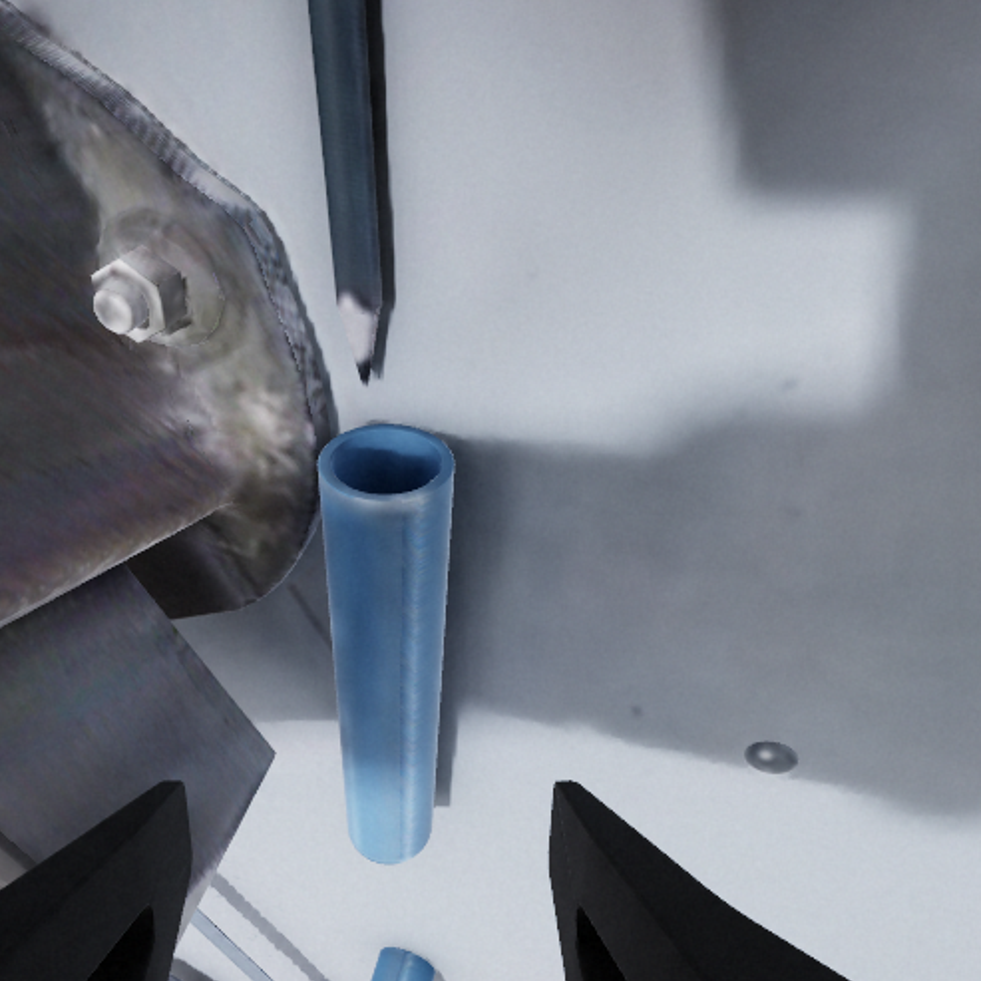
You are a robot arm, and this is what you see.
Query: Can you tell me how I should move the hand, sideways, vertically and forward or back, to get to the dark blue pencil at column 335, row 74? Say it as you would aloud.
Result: left: four millimetres / up: ninety-three millimetres / forward: twenty-one millimetres
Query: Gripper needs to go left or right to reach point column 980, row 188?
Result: right
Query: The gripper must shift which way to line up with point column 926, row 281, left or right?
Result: right
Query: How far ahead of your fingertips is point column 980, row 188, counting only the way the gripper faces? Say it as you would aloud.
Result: nine millimetres
